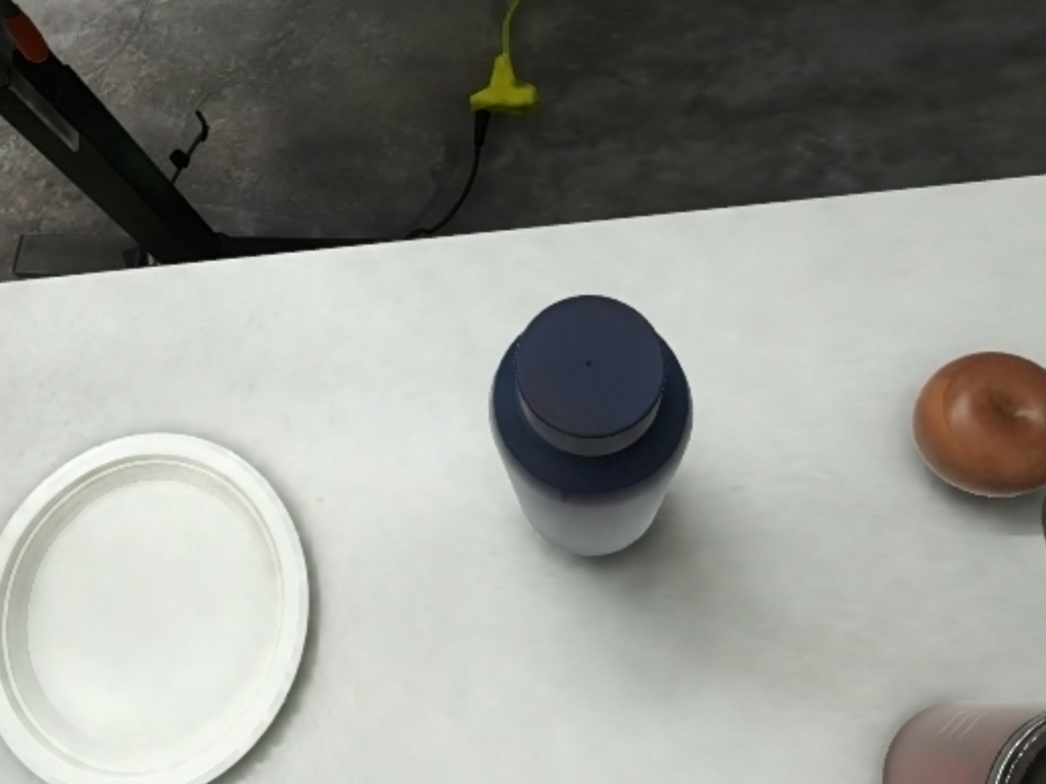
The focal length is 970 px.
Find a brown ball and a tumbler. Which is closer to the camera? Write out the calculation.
Brown ball: at (1002, 421), depth ~ 42.5 cm
Tumbler: at (925, 764), depth ~ 37.4 cm
Compare the depths: 37.4 < 42.5
Closer: tumbler
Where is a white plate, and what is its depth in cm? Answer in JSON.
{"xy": [206, 631], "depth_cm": 49.8}
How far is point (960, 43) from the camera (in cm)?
149.6
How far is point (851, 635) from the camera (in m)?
0.450
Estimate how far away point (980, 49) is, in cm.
148.7
